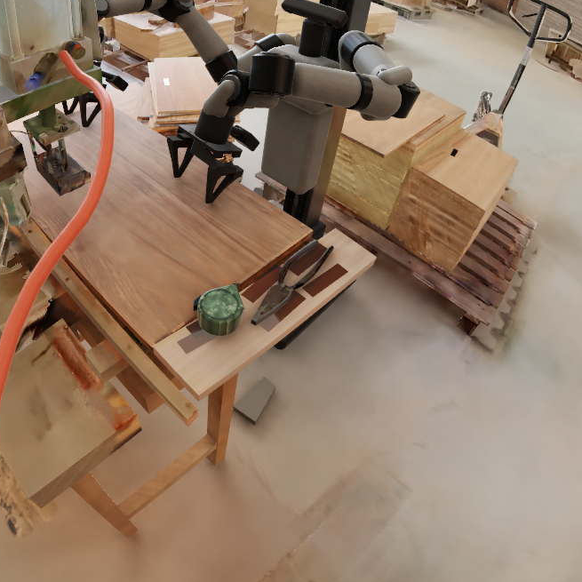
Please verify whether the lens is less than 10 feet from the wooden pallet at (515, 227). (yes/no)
yes
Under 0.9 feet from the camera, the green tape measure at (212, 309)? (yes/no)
no
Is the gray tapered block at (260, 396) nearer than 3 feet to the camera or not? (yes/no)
no
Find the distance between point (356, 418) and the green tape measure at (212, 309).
3 feet
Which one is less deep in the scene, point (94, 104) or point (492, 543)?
point (94, 104)
